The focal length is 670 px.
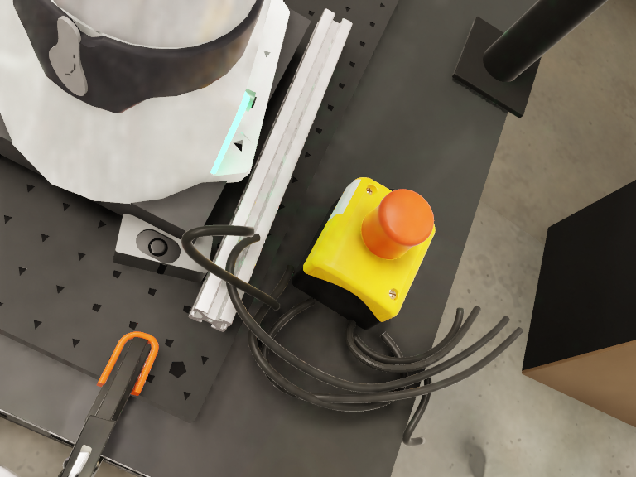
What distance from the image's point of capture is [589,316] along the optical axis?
57.00 inches

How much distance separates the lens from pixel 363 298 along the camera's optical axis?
446 mm

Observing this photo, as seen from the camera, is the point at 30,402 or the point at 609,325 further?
the point at 609,325

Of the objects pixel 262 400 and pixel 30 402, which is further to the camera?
pixel 262 400

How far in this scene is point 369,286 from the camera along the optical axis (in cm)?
43.9

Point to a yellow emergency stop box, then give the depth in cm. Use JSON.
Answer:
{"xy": [390, 232], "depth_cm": 41.3}

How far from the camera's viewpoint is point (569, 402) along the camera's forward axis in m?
1.611

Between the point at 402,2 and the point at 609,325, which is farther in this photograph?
the point at 609,325

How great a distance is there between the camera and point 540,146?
6.148 ft

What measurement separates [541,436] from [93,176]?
1423 millimetres

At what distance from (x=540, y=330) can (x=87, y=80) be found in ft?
4.811

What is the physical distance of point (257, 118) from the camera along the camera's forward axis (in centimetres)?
45.5

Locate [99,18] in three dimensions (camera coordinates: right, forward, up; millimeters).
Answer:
(-91, 277, 91)

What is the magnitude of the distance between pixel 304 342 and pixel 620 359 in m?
1.100

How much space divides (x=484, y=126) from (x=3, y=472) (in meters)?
0.507

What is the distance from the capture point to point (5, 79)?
0.381m

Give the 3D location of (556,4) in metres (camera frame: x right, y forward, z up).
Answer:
(0.191, 0.535, 0.188)

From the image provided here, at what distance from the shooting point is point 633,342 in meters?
1.286
